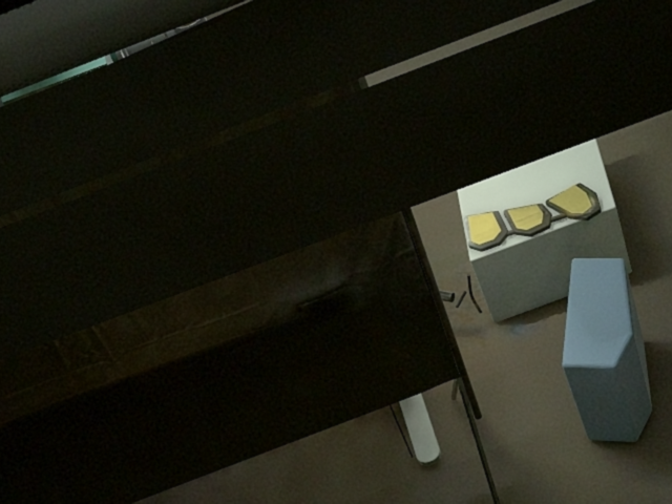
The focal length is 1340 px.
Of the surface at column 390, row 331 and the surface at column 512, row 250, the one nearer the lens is the surface at column 390, row 331.
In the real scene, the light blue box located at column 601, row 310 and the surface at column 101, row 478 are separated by 1.42 m, point to point.
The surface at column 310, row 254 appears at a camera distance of 3.17 m.
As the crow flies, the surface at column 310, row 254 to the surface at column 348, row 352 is 0.38 m.
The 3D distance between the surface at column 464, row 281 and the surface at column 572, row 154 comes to 0.55 m.
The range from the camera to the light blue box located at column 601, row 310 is 3.61 m.
